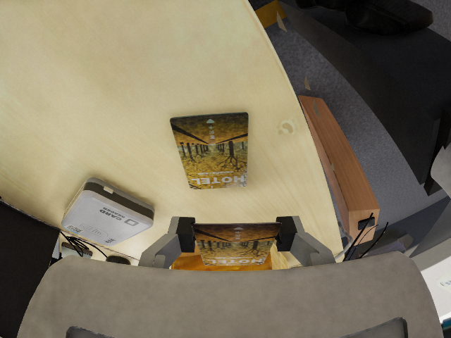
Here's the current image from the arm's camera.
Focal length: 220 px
I want the one farther from the camera, the card reader or the card at <225, 153>.
1: the card
2: the card reader
=> 2
Looking at the card at <225, 153>, how wide is it?
1: 5.4 centimetres
2: 11.4 centimetres
3: 51.8 centimetres
4: 24.3 centimetres
=> 1
